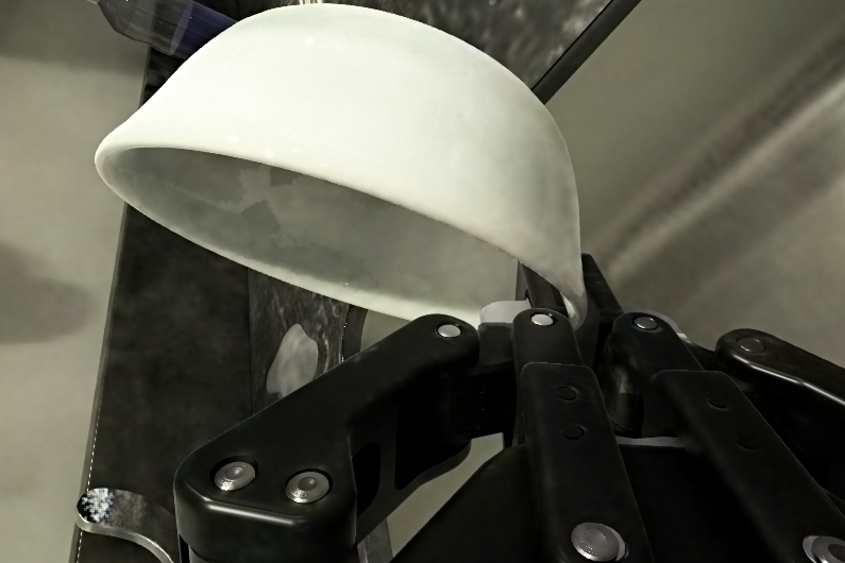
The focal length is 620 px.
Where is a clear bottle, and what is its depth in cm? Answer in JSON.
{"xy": [174, 13], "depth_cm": 58.8}
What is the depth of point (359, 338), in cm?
38.6
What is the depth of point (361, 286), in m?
0.20
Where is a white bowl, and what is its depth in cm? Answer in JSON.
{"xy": [268, 152], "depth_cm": 9.9}
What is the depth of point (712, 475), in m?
0.08
